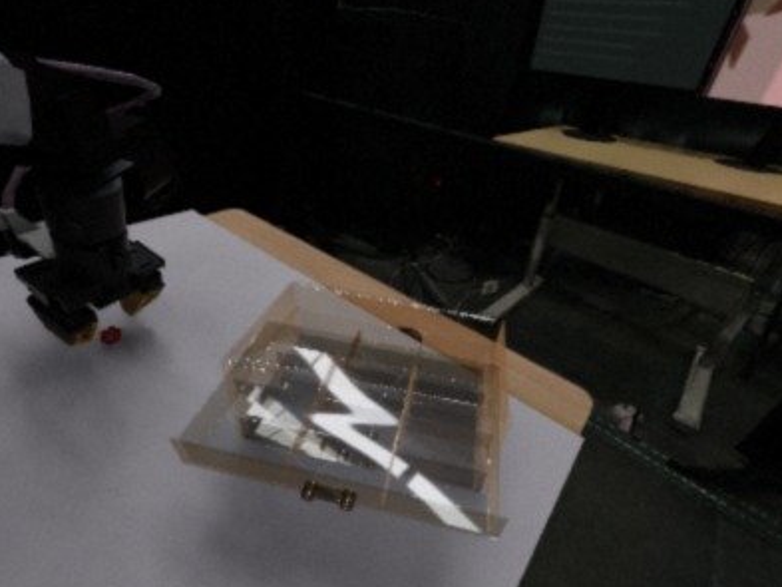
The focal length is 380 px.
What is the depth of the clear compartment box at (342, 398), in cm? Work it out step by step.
Real span ≈ 22.6 cm
Edges: (223, 375), (507, 430)
Apparent span = sqrt((507 - 223)^2 + (430 - 375)^2) = 289 px
Depth = focal length * real span / apparent span = 380 * 22.6 / 289 = 29.7 cm
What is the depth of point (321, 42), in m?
1.618
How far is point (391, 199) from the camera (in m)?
1.821
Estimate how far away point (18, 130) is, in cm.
24.3
